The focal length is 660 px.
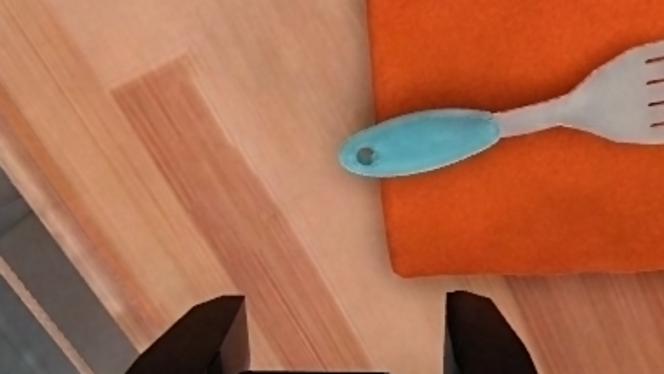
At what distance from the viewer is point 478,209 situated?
0.222 m

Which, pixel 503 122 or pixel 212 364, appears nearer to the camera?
pixel 212 364

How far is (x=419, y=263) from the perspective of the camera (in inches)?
9.12

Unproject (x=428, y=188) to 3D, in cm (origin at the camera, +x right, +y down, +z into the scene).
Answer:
(3.3, 0.0, 22.2)

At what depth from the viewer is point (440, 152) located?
204 millimetres

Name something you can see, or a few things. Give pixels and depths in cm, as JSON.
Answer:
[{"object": "turquoise handled slotted spatula", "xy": [398, 148], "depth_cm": 20.5}, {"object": "orange cloth", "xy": [498, 2], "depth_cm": 19.7}]

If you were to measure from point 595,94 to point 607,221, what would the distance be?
46 millimetres

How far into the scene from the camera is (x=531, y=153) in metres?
0.214

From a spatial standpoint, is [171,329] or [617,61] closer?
[171,329]

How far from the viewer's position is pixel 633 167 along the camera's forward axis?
0.212 m

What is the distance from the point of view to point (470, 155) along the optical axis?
20.8cm

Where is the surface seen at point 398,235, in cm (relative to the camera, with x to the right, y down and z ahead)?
(2.4, 1.7, 22.9)

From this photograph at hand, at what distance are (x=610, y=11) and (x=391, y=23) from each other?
0.067 meters

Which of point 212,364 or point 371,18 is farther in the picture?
point 371,18

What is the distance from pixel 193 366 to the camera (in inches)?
5.52

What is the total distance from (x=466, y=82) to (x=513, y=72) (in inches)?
0.59

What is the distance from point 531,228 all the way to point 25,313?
37.9cm

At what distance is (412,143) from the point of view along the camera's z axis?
0.668 feet
